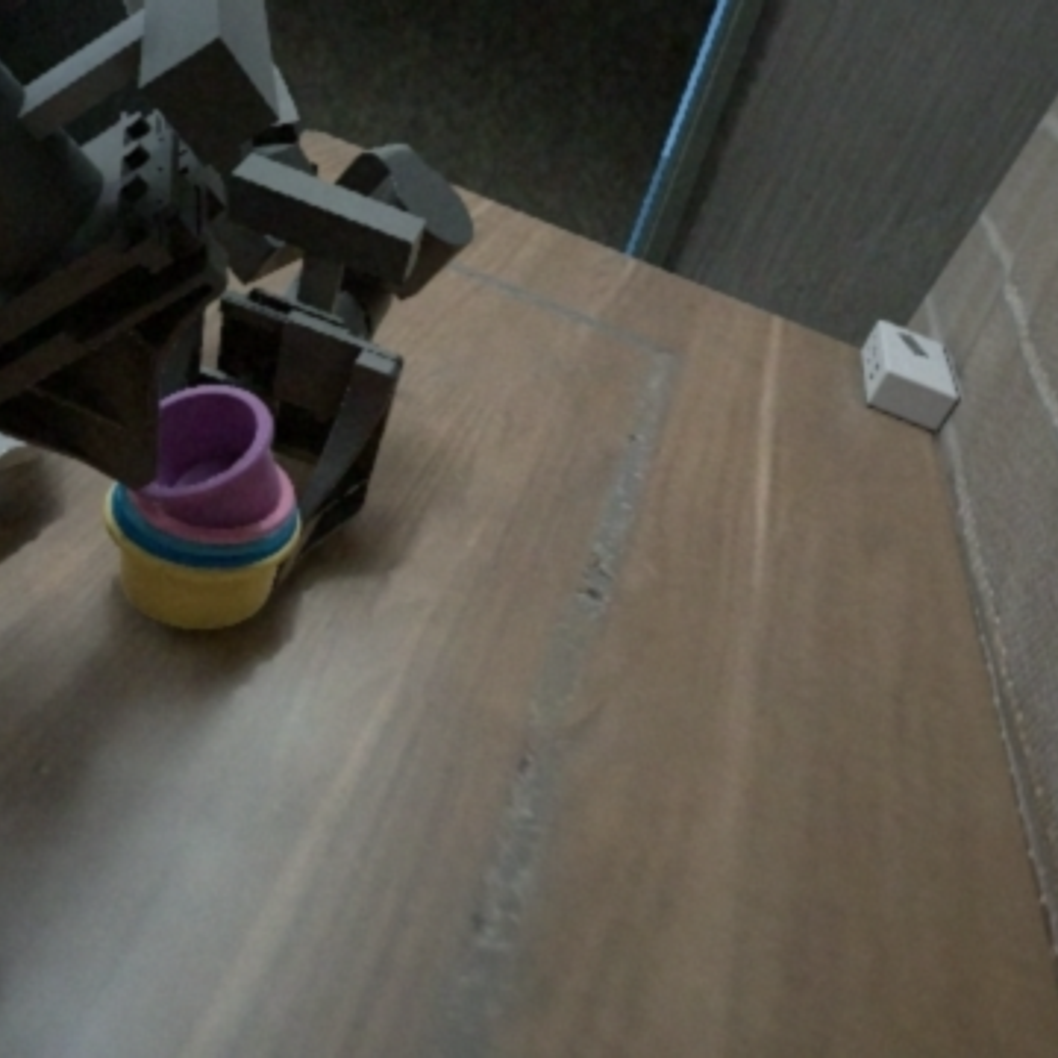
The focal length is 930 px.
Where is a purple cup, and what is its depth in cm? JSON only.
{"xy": [233, 456], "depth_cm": 44.7}
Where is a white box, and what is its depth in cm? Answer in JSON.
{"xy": [924, 380], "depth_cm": 87.7}
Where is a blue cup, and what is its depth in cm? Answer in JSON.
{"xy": [239, 559], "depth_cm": 40.8}
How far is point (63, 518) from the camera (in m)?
0.47
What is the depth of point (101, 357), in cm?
32.4
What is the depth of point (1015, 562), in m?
0.66
